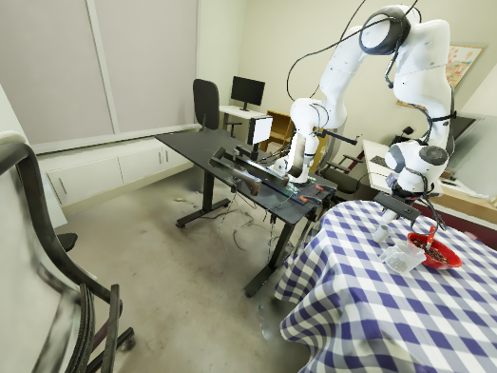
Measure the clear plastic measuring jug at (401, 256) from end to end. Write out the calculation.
Physical size: about 11.2 cm
Endpoints: (388, 266), (416, 247)
Apparent size = sqrt((416 - 388)^2 + (266 - 247)^2) = 34 px
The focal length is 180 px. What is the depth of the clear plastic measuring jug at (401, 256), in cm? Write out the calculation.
Depth = focal length * physical size / apparent size = 180 * 11.2 / 34 = 59.3 cm
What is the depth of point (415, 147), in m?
0.575
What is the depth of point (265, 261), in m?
1.465
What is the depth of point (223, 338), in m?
0.987
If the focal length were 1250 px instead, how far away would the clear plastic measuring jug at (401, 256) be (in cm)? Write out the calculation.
Depth = focal length * physical size / apparent size = 1250 * 11.2 / 34 = 411.8 cm
